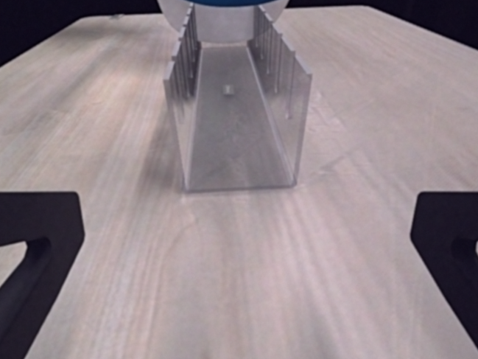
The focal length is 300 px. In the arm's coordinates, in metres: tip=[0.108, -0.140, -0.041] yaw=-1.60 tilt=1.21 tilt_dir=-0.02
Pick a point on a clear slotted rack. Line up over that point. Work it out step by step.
Clear slotted rack: pixel (224, 122)
Going straight down, the gripper lands at: (246, 318)
Offset right in the image ≈ -0.011 m
Offset up in the image ≈ 0.152 m
Image right, in the arm's axes = (cos(yaw), sin(yaw)) = (cos(-1.60), sin(-1.60)) = (-0.029, -1.000)
Image up, in the arm's axes = (-sin(yaw), cos(yaw)) = (1.000, -0.029)
Move = offset right * image right + offset up * image up = -0.011 * (-0.029, -1.000) + 0.152 * (1.000, -0.029) = (0.152, 0.007) m
Goal = tip + move = (0.108, -0.140) + (0.152, 0.007) = (0.260, -0.133) m
Length of the move = sqrt(0.152^2 + 0.007^2) = 0.152 m
Already lined up (within 0.02 m)? 0.152 >= 0.02, so no
